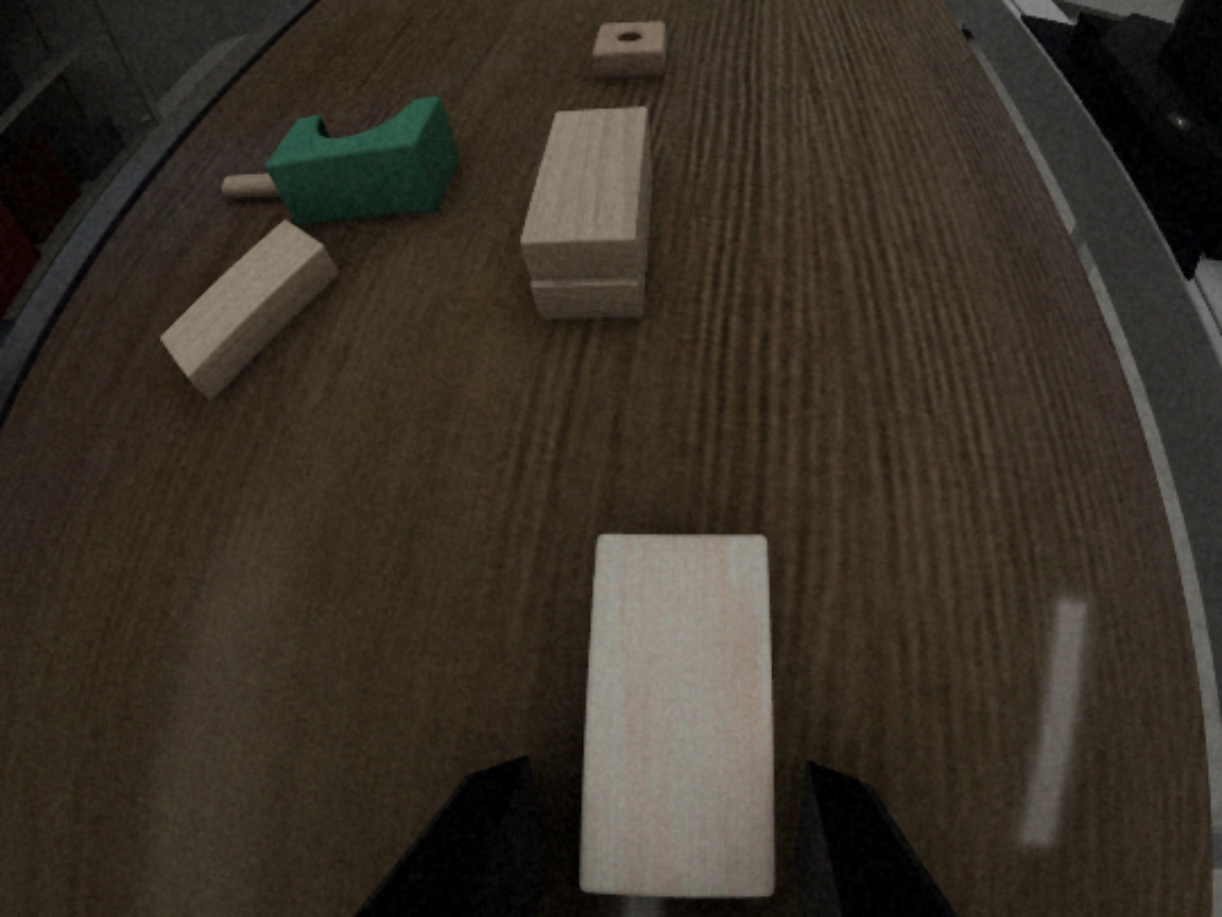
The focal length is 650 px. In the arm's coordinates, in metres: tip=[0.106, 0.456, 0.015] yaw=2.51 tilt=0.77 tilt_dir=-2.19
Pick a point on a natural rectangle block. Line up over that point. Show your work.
Natural rectangle block: at (279, 261)
Going straight down, the gripper lands at: (675, 807)
Error right in the picture: about -0.124 m
Error up in the picture: about 0.130 m
Picture right, in the arm's axes = (cos(yaw), sin(yaw)) = (cos(2.51), sin(2.51)) = (-0.807, 0.590)
Picture up, in the arm's axes = (-sin(yaw), cos(yaw)) = (-0.590, -0.807)
Move = error right * picture right + error up * picture up = -0.124 * (-0.807, 0.590) + 0.130 * (-0.590, -0.807) = (0.023, -0.178) m
Goal = tip + move = (0.106, 0.456) + (0.023, -0.178) = (0.129, 0.278) m
Distance to move = sqrt(0.023^2 + (-0.178)^2) = 0.179 m
Lined up before moving (within 0.02 m)? 0.179 >= 0.02, so no
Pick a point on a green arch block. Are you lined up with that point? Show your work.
Green arch block: at (415, 180)
Going straight down, the gripper lands at: (675, 807)
Error right in the picture: about -0.085 m
Error up in the picture: about 0.162 m
Picture right, in the arm's axes = (cos(yaw), sin(yaw)) = (cos(2.51), sin(2.51)) = (-0.807, 0.590)
Picture up, in the arm's axes = (-sin(yaw), cos(yaw)) = (-0.590, -0.807)
Move = error right * picture right + error up * picture up = -0.085 * (-0.807, 0.590) + 0.162 * (-0.590, -0.807) = (-0.027, -0.181) m
Goal = tip + move = (0.106, 0.456) + (-0.027, -0.181) = (0.079, 0.275) m
Distance to move = sqrt((-0.027)^2 + (-0.181)^2) = 0.183 m
Lined up (within 0.02 m)? 0.183 >= 0.02, so no
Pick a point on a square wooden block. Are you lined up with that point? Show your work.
Square wooden block: at (625, 57)
Going straight down, the gripper lands at: (675, 807)
Error right in the picture: about -0.025 m
Error up in the picture: about 0.241 m
Picture right, in the arm's axes = (cos(yaw), sin(yaw)) = (cos(2.51), sin(2.51)) = (-0.807, 0.590)
Picture up, in the arm's axes = (-sin(yaw), cos(yaw)) = (-0.590, -0.807)
Move = error right * picture right + error up * picture up = -0.025 * (-0.807, 0.590) + 0.241 * (-0.590, -0.807) = (-0.122, -0.209) m
Goal = tip + move = (0.106, 0.456) + (-0.122, -0.209) = (-0.016, 0.247) m
Distance to move = sqrt((-0.122)^2 + (-0.209)^2) = 0.242 m
Lined up (within 0.02 m)? 0.242 >= 0.02, so no
